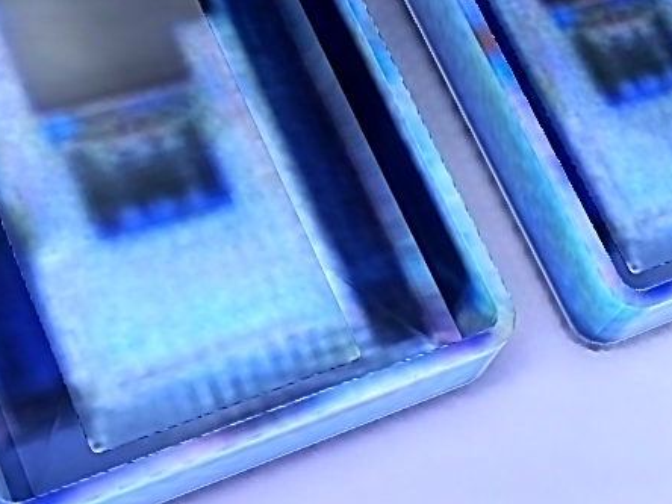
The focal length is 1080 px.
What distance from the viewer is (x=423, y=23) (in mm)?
181

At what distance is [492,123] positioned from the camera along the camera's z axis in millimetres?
168

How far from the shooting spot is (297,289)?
16.0 centimetres

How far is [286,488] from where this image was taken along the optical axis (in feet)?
0.493

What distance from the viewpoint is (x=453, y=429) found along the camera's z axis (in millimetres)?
157

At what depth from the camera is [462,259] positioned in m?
0.151

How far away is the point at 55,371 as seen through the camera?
15.1cm

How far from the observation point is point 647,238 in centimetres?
17.2

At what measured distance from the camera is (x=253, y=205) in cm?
16.5

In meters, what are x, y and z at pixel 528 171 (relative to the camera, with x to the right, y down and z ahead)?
(0.029, -0.012, 0.161)
